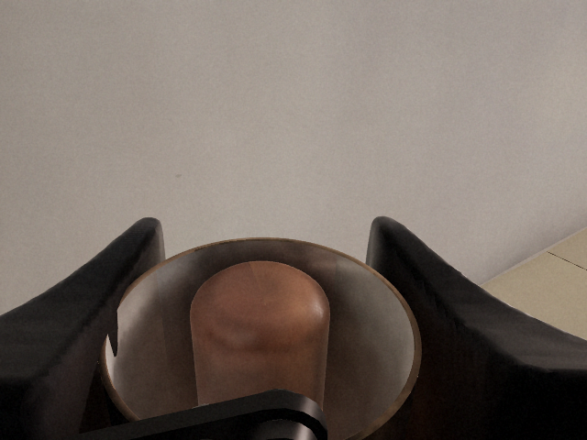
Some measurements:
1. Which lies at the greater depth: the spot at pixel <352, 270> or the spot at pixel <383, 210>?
spot at pixel <383, 210>
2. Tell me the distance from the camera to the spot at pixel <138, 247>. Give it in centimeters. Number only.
10.3
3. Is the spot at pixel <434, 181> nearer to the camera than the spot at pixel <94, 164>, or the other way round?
spot at pixel <94, 164>
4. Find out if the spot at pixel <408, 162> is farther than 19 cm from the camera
Yes.
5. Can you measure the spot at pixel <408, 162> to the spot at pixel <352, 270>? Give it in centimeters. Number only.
38.3
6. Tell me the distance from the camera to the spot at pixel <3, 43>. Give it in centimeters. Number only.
25.3
